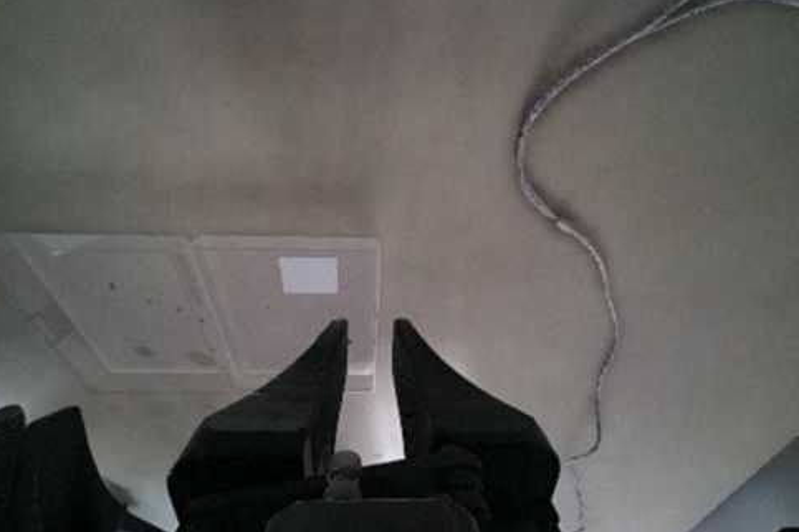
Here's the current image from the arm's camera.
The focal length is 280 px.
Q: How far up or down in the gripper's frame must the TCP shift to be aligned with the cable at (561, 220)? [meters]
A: up: 0.047 m
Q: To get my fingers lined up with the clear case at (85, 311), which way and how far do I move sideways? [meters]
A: left: 0.166 m
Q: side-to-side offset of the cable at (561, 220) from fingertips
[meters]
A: right: 0.091 m
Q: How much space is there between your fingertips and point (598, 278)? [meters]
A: roughly 0.135 m
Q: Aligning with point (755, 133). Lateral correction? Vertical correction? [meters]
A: right: 0.164 m / up: 0.084 m
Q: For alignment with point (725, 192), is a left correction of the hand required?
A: no
